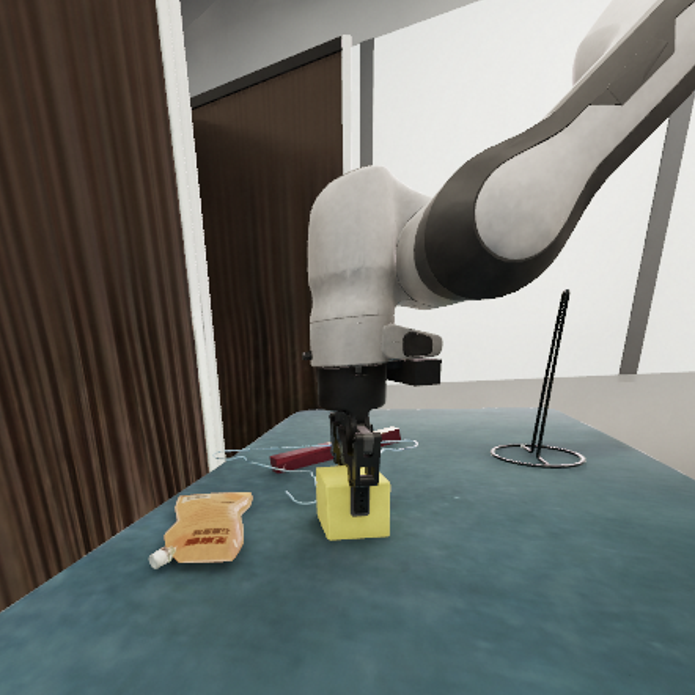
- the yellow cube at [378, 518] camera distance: 39 cm
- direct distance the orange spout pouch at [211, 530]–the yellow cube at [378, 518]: 19 cm
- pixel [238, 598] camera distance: 26 cm
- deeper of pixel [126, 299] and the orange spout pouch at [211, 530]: Pixel [126, 299]
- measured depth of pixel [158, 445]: 66 cm
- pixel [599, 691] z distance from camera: 22 cm
